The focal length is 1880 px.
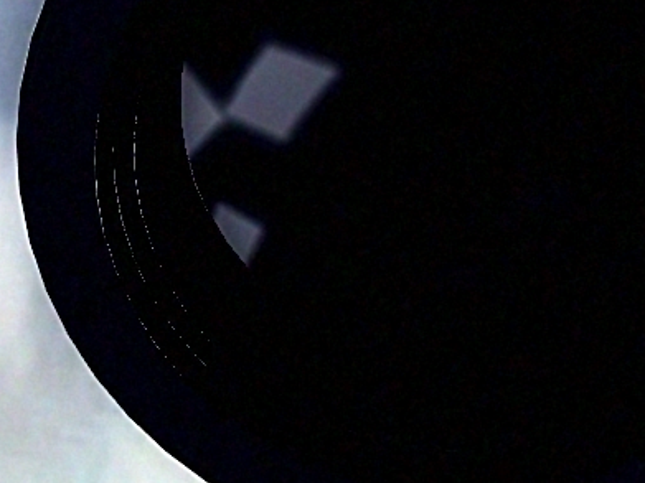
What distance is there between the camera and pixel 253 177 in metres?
0.15

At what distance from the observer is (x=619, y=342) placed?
0.507ft

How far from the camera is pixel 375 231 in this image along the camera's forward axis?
0.515ft

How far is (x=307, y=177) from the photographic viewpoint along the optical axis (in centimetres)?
15.5

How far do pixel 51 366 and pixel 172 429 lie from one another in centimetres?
2.9

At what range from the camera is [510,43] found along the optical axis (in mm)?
149

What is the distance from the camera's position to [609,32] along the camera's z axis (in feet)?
0.48

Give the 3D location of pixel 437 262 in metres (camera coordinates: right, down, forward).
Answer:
(0.010, 0.002, 0.157)

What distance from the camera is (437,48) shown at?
0.494ft

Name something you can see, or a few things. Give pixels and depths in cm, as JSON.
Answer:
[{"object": "round black disc", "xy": [388, 220], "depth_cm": 15.7}]

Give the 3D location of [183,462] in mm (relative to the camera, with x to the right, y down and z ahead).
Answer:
(-11, 17, 148)

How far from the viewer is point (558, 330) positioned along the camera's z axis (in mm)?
156
